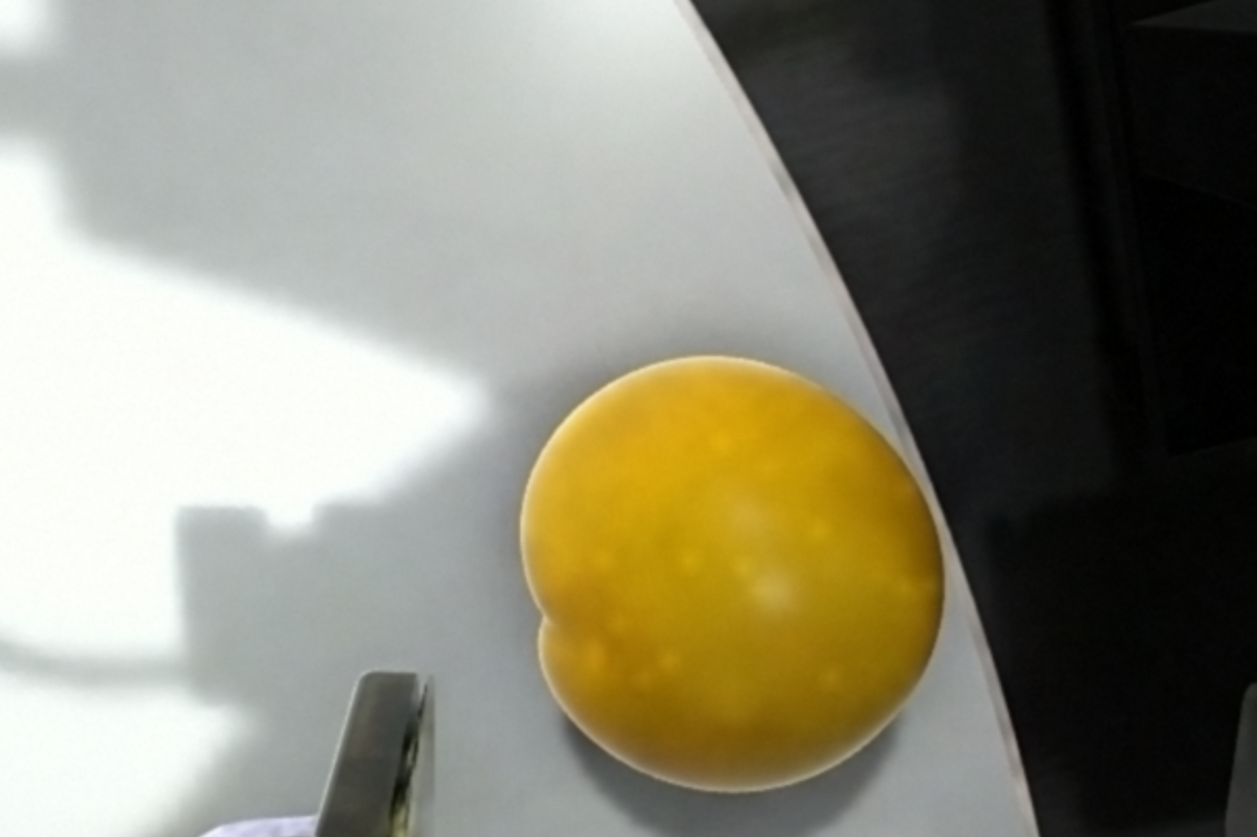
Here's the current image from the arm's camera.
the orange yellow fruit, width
~2.1 inches.
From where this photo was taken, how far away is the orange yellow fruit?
~7.4 inches.
